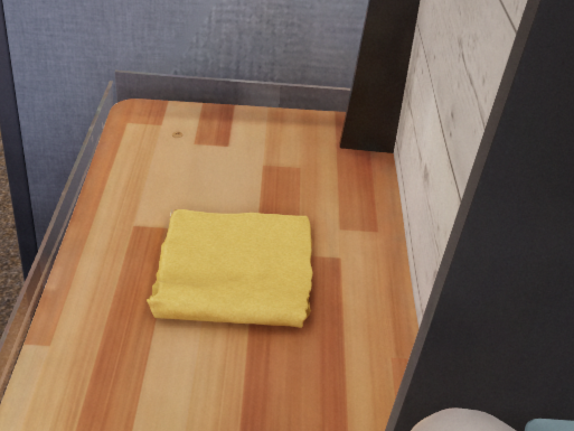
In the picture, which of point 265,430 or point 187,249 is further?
point 187,249

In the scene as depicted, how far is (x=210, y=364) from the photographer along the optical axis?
472 millimetres

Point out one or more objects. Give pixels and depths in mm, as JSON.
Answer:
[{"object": "folded yellow cloth", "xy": [216, 277], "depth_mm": 518}]

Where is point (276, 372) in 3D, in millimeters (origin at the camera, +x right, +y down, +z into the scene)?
(-6, 92, 471)

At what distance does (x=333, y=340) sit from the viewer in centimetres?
49.3

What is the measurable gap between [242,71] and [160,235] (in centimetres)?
21.9

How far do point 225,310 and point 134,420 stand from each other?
0.09 metres

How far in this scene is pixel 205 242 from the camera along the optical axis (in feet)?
1.79

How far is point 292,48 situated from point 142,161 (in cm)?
17.8

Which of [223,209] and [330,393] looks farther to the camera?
[223,209]

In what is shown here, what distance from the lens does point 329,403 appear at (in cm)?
45.6

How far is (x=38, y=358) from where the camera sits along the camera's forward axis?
46.7cm

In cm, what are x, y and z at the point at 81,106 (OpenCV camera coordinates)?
(-19.4, -10.2, 73.4)

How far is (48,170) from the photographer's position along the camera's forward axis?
0.78m

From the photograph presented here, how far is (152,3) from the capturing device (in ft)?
2.21

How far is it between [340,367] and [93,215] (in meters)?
0.22

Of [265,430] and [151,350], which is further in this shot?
[151,350]

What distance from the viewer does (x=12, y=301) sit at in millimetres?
1207
